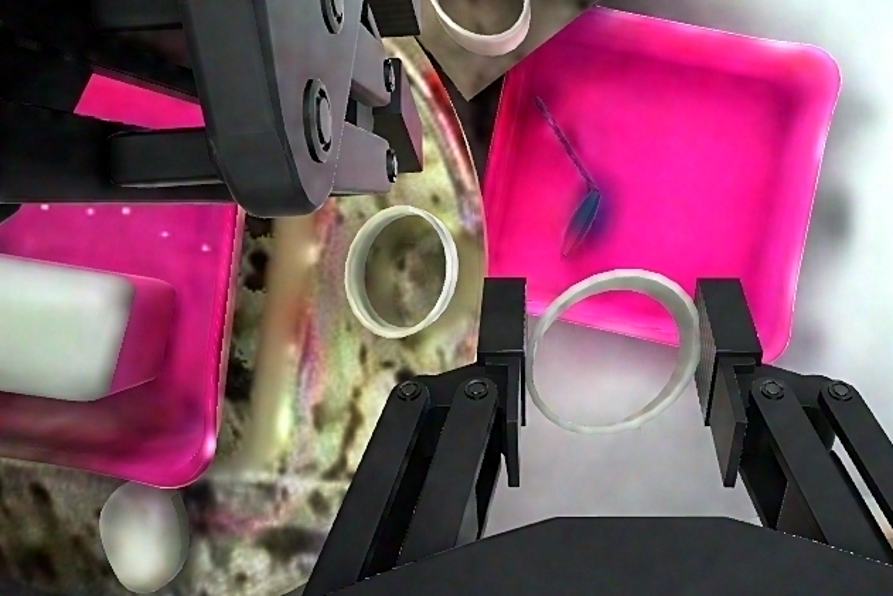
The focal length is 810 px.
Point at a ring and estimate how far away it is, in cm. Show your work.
Pixel: (671, 299)
Opposite edges: (612, 270), (612, 434)
Size in pixels = 434 - 270 = 164 px
Actual size ≈ 2.9 cm
Distance = focal length × actual size / size in pixels = 810 × 2.9 / 164 = 14.3 cm
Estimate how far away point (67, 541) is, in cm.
22.2
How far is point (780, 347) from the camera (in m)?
0.251
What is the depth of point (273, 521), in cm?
22.3
